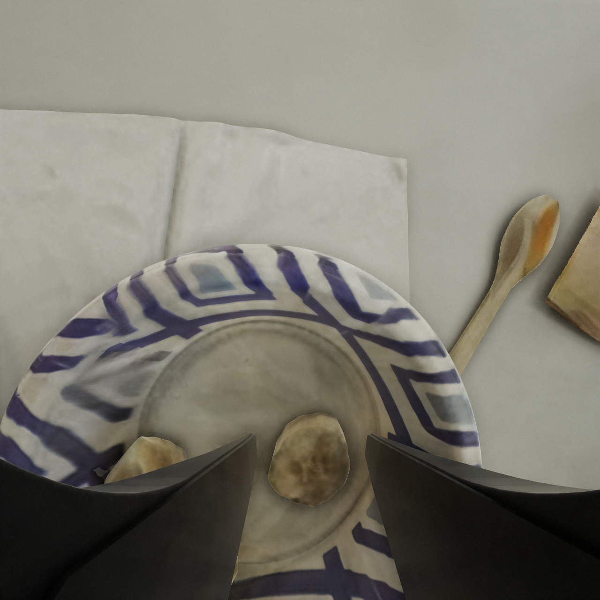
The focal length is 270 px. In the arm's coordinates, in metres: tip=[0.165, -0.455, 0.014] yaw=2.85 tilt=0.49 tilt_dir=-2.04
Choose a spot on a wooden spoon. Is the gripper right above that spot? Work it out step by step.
Wooden spoon: at (536, 213)
Spot straight below the gripper: (308, 432)
Offset right in the image ≈ 0.116 m
Offset up in the image ≈ 0.103 m
Image right, in the arm's axes = (cos(yaw), sin(yaw)) = (cos(2.85), sin(2.85)) = (-0.958, 0.287)
Image up, in the arm's axes = (-sin(yaw), cos(yaw)) = (-0.287, -0.958)
Move = offset right · image right + offset up · image up = 0.116 · (-0.958, 0.287) + 0.103 · (-0.287, -0.958) = (-0.141, -0.065) m
New position = tip + move = (0.165, -0.455) + (-0.141, -0.065) = (0.024, -0.520) m
Length of the move = √((-0.141)² + (-0.065)²) = 0.155 m
Lined up (within 0.02 m)? 0.155 ≥ 0.02, so no
